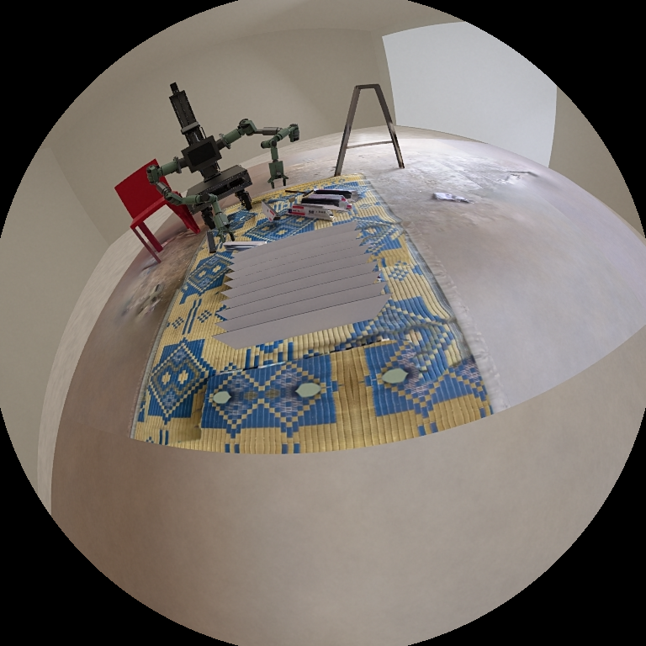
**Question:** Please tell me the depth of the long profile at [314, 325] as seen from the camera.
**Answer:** Somewhere near 81.8 centimeters.

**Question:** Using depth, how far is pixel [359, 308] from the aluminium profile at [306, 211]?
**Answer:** The distance is about 92.2 centimeters.

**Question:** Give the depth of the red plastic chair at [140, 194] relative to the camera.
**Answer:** About 137.3 centimeters.

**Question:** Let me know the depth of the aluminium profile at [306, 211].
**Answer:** About 137.7 centimeters.

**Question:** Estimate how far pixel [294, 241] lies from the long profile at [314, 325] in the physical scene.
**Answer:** About 51.7 centimeters apart.

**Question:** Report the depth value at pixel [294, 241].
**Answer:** Close to 110.4 centimeters.

